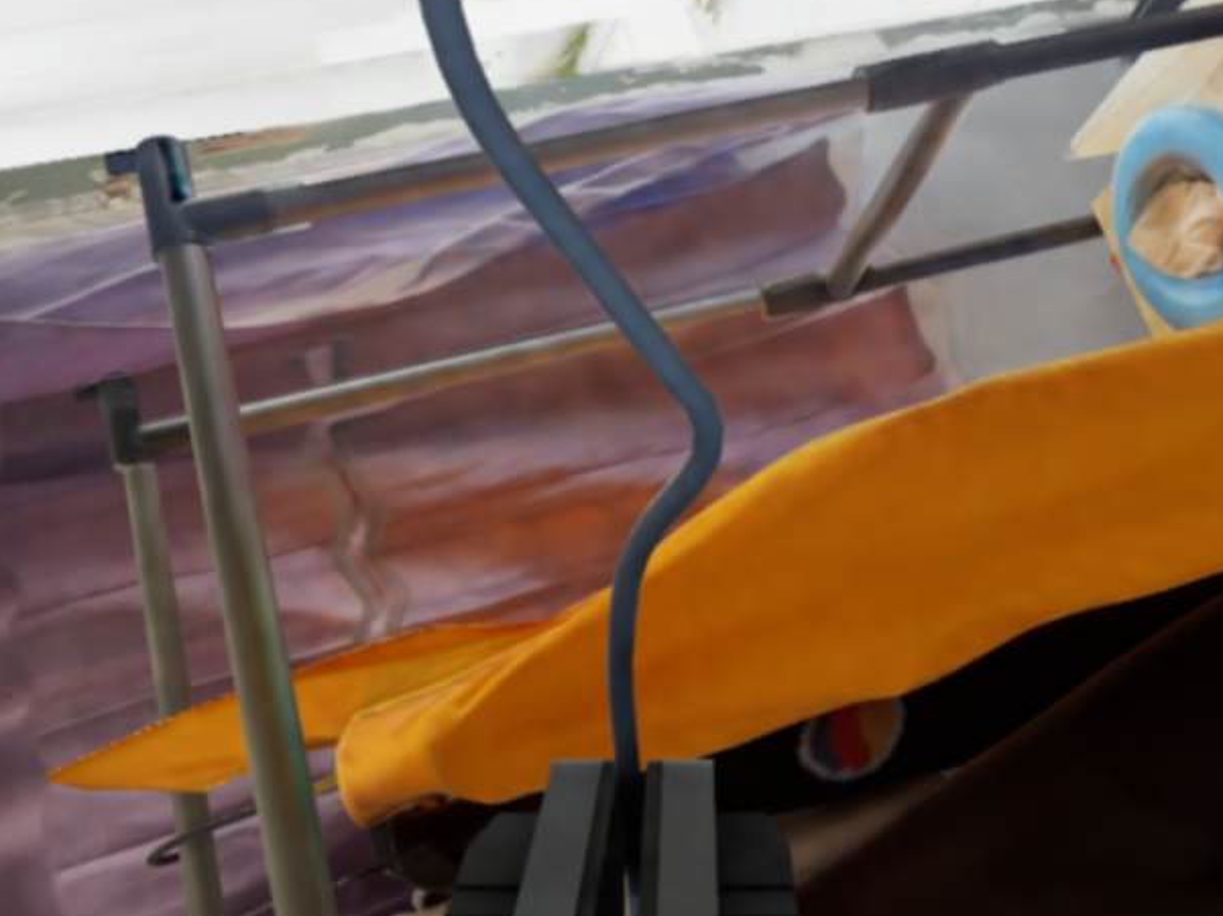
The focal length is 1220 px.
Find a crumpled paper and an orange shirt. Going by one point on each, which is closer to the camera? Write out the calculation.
Crumpled paper: at (1183, 229), depth ≈ 86.2 cm
Orange shirt: at (841, 558), depth ≈ 48.9 cm
Comparison: 48.9 < 86.2
Closer: orange shirt
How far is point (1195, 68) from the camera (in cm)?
91.3
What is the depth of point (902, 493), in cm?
49.3
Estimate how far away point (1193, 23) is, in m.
0.723
